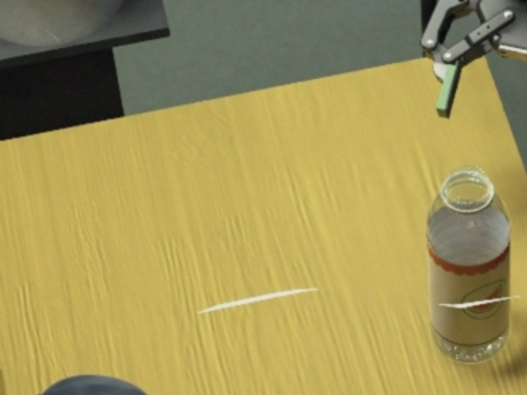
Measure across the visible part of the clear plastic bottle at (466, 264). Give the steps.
Actual size ≈ 6.4 cm
Opposite edges: (428, 264), (509, 264)
Apparent size = 509 - 428 = 81 px
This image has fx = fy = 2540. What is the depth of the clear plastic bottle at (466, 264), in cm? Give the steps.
Distance from the camera = focal length × actual size / apparent size = 2540 × 6.4 / 81 = 200.7 cm
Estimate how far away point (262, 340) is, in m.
2.08
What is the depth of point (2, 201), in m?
2.19
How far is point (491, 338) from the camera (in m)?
2.04
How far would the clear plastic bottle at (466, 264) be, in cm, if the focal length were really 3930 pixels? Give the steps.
Distance from the camera = focal length × actual size / apparent size = 3930 × 6.4 / 81 = 310.5 cm
